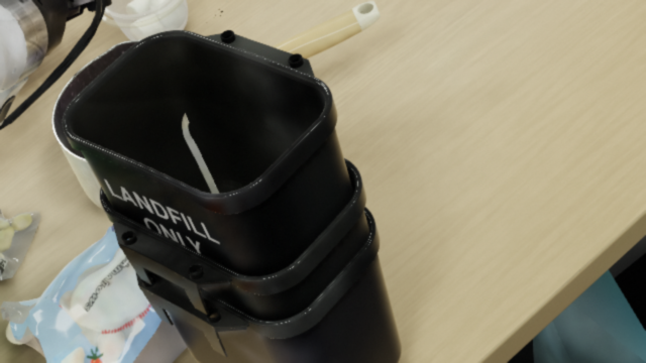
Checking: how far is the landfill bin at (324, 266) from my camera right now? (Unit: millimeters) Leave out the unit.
1129
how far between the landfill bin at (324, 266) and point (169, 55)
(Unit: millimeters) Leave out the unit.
204
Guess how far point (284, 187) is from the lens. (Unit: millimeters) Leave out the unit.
1068
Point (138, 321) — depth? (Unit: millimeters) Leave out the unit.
1299
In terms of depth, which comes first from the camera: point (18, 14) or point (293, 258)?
point (293, 258)
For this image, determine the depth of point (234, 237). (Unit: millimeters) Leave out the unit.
1075
